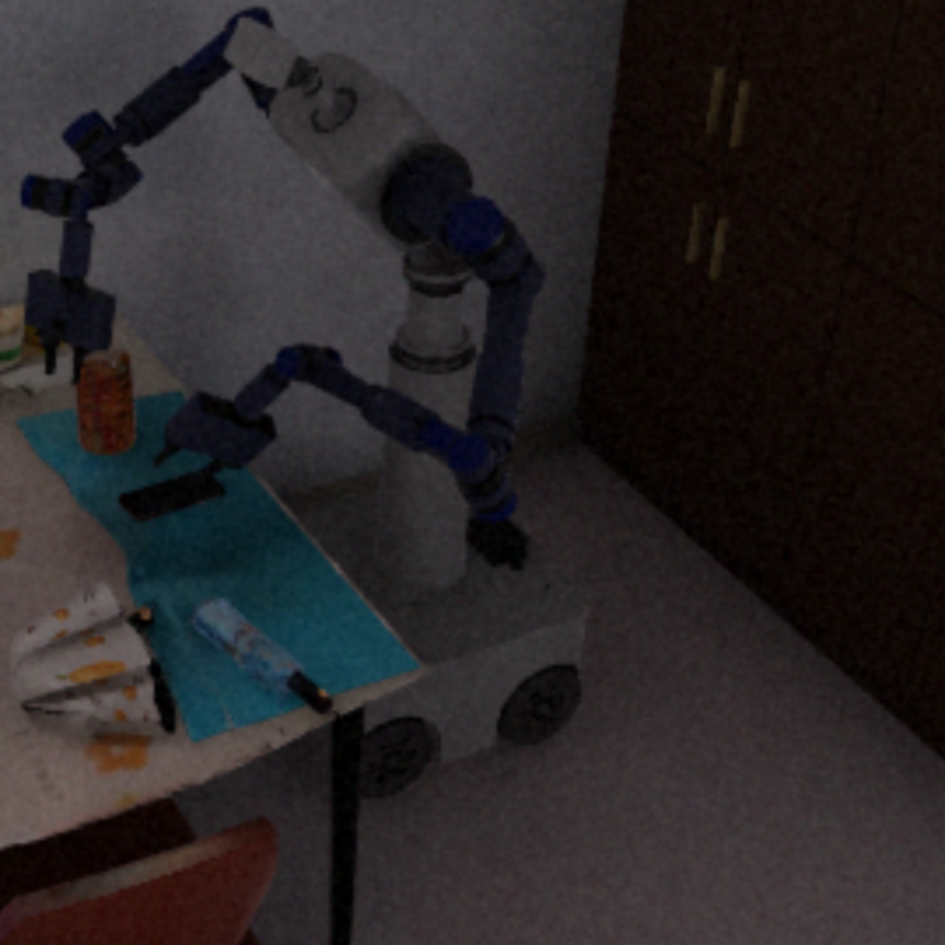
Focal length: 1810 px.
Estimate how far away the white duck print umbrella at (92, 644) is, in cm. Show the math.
Real size ≈ 21.1 cm
Opposite edges: (92, 588), (92, 734)
Size in the image = 734 - 588 = 146 px
Distance from the camera = focal length · real size / size in the image = 1810 · 21.1 / 146 = 261.6 cm
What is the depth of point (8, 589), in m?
2.839
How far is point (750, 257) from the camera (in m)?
3.768
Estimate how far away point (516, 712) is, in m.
3.570
